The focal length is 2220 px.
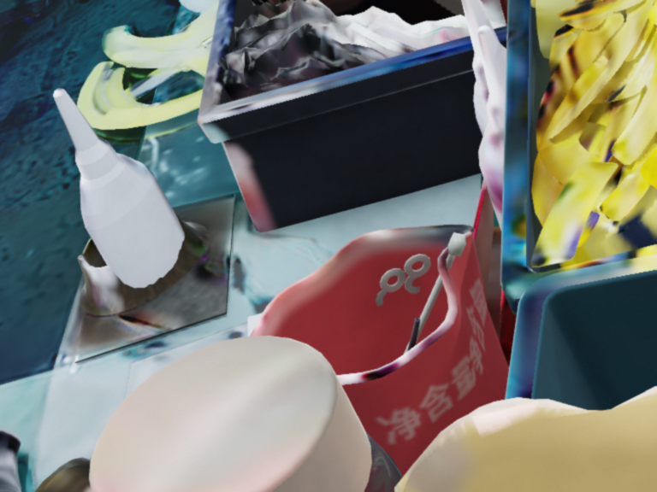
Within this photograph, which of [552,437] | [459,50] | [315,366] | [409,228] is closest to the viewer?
[552,437]

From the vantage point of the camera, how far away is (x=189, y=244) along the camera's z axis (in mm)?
896

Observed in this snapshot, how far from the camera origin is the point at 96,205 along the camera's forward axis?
0.863m

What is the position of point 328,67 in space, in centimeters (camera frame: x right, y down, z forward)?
(0.0, -7.0, 87.2)

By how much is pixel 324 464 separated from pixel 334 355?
0.233 metres

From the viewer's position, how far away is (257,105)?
84.6 cm

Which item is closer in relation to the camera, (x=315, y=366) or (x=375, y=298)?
(x=315, y=366)

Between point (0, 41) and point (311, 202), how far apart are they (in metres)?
0.291

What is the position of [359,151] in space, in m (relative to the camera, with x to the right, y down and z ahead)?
(0.012, -0.037, 0.864)

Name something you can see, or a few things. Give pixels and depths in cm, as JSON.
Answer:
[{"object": "white tapered container", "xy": [134, 231], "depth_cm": 87.3}, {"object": "brownish-grey square slab", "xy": [165, 304], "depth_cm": 87.9}]

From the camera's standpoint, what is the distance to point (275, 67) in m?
0.877

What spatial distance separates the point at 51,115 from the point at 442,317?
1.141 ft

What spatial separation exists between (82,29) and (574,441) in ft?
2.113

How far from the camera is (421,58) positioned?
828 millimetres

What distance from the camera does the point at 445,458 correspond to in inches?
19.53

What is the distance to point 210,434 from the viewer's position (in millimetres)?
519

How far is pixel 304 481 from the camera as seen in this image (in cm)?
50.3

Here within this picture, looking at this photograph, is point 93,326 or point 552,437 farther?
point 93,326
